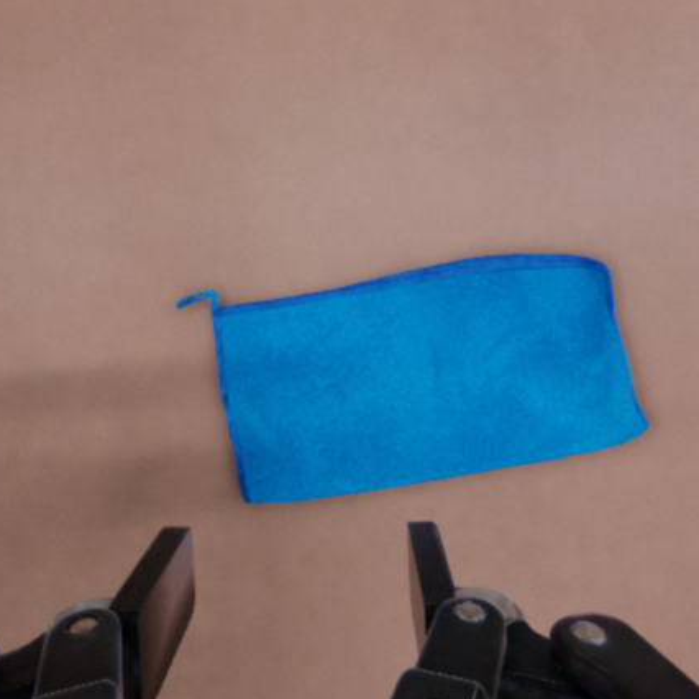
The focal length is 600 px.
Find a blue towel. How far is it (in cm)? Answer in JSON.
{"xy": [351, 351], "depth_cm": 43.8}
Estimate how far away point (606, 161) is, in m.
0.435
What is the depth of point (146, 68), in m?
0.437
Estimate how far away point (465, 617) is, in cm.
10.1
